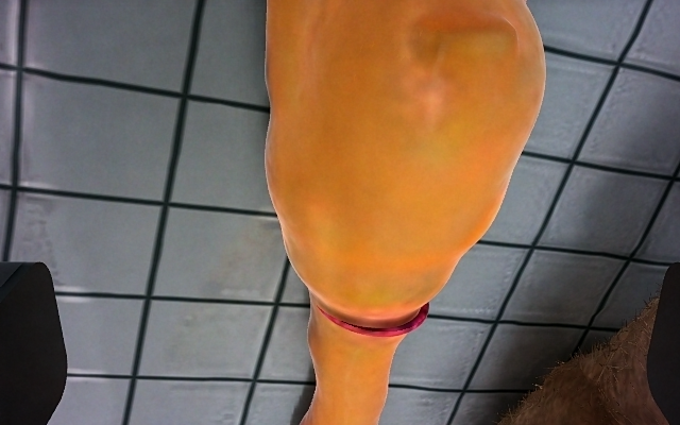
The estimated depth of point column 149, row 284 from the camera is 23.7 centimeters.
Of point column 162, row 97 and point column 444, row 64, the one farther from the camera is point column 162, row 97.
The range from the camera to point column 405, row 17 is 15.2 centimeters.
